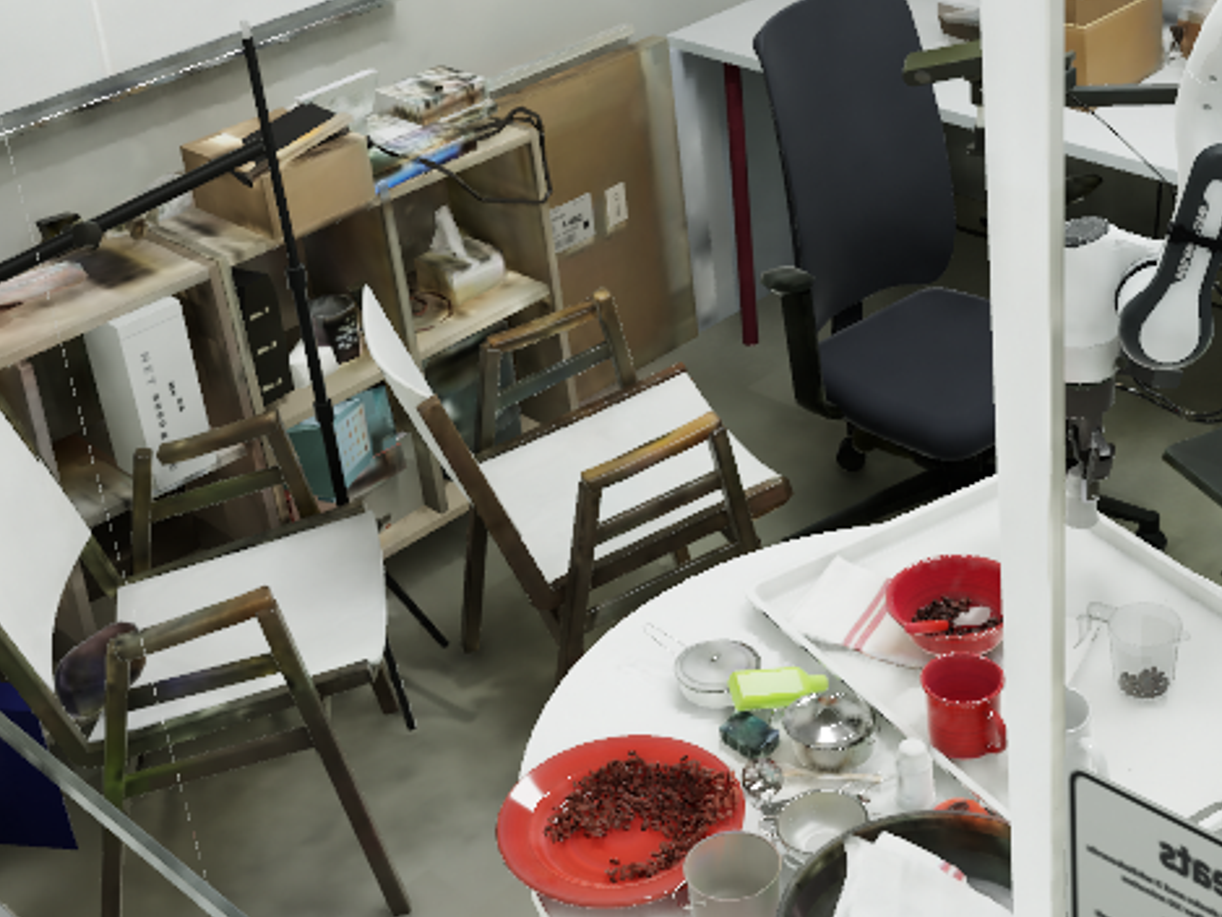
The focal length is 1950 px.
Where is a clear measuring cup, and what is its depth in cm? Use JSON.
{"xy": [1139, 655], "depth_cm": 212.3}
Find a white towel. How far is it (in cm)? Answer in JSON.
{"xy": [897, 910], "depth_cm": 179.1}
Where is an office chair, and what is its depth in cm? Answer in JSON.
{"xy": [892, 214], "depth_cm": 370.6}
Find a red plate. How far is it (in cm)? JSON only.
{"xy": [566, 868], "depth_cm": 201.2}
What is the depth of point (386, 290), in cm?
354.6
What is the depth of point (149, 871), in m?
3.118
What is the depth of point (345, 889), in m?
3.044
